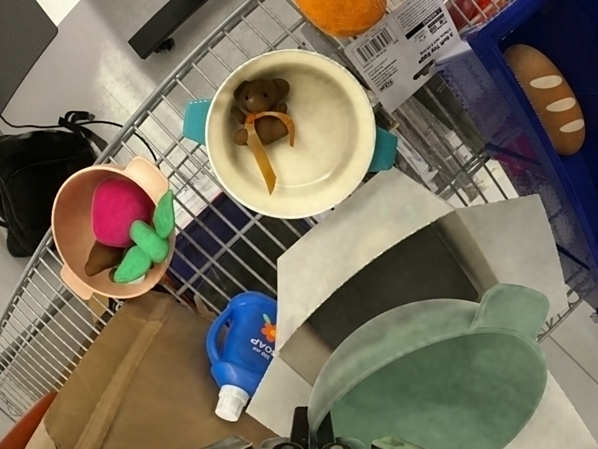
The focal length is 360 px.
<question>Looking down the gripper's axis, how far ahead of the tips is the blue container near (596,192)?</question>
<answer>17.9 cm.</answer>
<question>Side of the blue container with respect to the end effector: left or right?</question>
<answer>Right.</answer>
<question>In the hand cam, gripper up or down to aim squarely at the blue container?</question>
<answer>Up.</answer>
